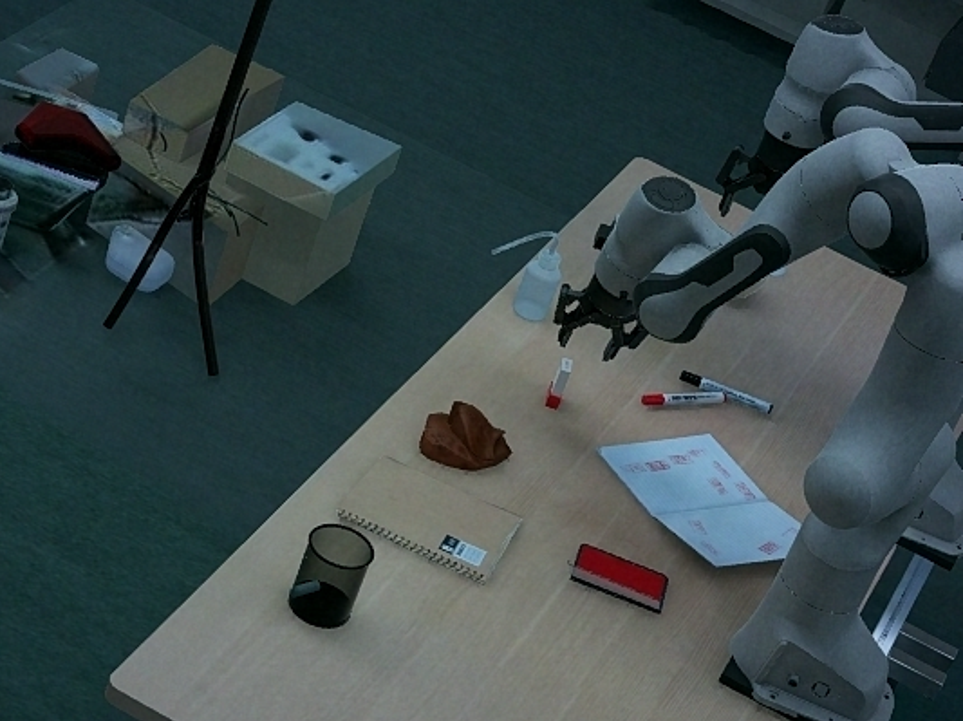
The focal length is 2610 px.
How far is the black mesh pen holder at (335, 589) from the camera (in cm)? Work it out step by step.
Actual size ≈ 12.9 cm
Edge pixels: (314, 626), (348, 526)
Size in the image = √((348 - 314)² + (626 - 526)²) = 106 px
Depth = focal length × actual size / size in the image = 2610 × 12.9 / 106 = 317.6 cm
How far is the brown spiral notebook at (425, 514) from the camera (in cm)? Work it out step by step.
Actual size ≈ 21.2 cm
Edge pixels: (358, 482), (504, 551)
Size in the image = √((504 - 358)² + (551 - 482)²) = 161 px
Depth = focal length × actual size / size in the image = 2610 × 21.2 / 161 = 343.7 cm
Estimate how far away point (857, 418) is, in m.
3.131
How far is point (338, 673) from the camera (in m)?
3.126
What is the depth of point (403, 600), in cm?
327.8
